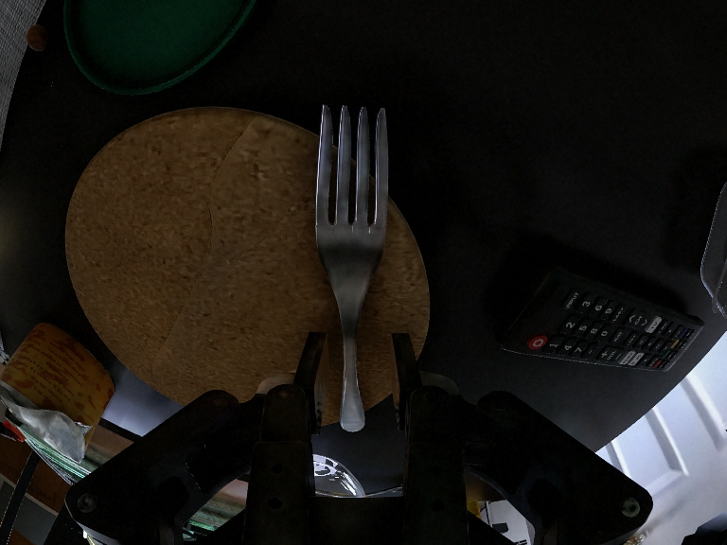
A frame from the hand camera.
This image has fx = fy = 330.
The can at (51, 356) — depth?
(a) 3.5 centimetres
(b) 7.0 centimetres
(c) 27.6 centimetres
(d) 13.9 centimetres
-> d
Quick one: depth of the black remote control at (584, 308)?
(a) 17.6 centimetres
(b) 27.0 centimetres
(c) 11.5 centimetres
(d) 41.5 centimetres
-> c
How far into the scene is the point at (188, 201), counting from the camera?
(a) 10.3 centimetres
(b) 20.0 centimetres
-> a
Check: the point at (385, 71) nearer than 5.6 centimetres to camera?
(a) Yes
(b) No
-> b
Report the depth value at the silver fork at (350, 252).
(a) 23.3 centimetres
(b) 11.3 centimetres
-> b
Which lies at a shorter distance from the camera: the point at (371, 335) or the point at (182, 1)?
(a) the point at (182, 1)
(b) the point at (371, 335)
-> a
